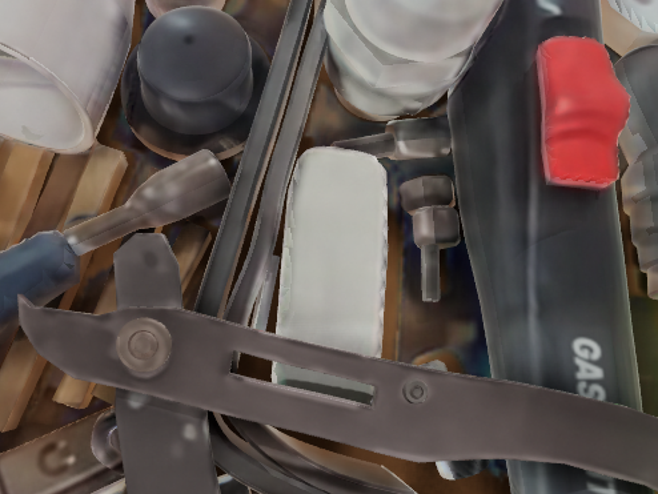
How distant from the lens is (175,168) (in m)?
0.093

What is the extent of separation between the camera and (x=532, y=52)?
10.5 cm

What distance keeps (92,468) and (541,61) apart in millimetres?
121

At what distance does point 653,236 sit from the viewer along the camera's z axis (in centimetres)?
11.7

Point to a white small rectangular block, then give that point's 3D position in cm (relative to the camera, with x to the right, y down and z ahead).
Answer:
(345, 248), at (0.1, 0.1, 9.4)

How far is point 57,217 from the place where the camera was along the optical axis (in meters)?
0.098

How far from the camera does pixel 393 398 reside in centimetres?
8.0

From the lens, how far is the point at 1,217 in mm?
94

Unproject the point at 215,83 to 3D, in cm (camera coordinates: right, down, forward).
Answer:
(-2.6, -3.5, 9.9)

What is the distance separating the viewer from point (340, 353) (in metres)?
0.079

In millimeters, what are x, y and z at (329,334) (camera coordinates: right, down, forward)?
(-2, 17, 89)

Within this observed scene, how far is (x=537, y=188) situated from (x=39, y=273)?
0.099 meters

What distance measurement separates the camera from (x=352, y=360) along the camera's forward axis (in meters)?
0.080

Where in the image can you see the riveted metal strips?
(156, 396)
